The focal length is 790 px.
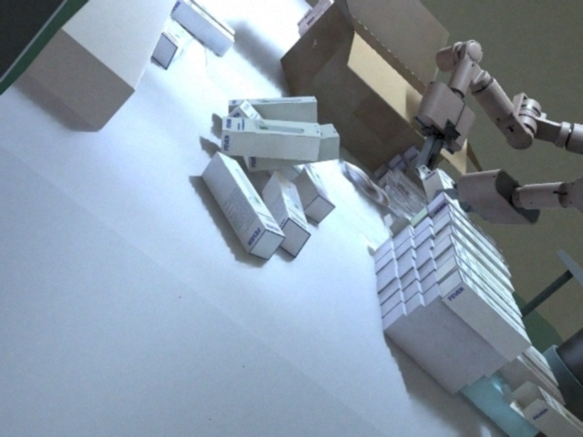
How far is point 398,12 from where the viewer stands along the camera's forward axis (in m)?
2.37

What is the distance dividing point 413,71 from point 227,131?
1.32m

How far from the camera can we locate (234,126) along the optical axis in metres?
1.24

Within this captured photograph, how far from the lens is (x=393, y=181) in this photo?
6.364ft

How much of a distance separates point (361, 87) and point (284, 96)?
0.20 metres

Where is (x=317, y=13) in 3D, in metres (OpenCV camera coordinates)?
(0.106, -0.839, 3.232)

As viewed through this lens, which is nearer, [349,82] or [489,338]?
[489,338]

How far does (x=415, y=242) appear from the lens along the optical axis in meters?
1.42

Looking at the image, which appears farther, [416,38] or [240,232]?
[416,38]

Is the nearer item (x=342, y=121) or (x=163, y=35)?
(x=163, y=35)

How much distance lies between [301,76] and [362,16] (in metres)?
0.37

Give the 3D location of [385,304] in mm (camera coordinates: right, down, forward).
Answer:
(153, 139, 1280)

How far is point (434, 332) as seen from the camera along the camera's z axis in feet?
3.94

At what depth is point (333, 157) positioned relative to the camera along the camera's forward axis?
1322 mm

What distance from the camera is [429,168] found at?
1.78 m

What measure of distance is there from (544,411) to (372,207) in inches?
26.75

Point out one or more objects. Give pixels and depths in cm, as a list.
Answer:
- white product box (432, 182): 170.6 cm
- white pouch (355, 170): 183.9 cm

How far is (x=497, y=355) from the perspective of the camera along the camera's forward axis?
120.6cm
